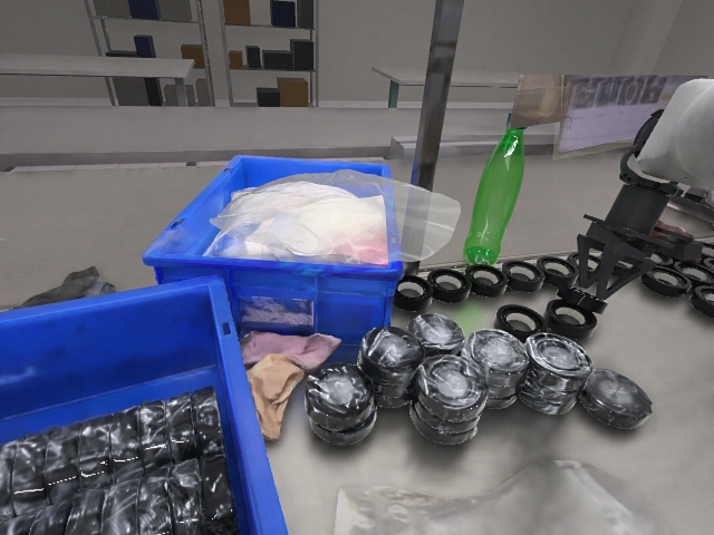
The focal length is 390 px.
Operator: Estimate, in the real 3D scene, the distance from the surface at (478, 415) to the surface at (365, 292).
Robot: 0.186 m
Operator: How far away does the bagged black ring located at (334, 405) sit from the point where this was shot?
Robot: 0.413 m
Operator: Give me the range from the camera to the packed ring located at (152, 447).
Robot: 0.335 m
